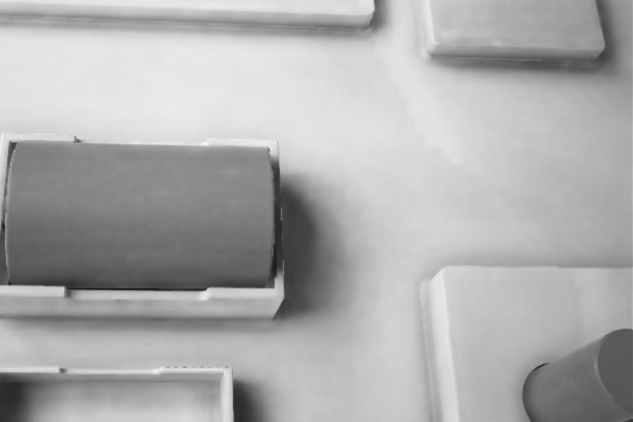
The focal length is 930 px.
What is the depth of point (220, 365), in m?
0.220
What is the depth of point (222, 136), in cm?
24.5
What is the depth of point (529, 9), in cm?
26.3
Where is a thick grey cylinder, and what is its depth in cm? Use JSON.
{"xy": [223, 196], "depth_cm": 20.3}
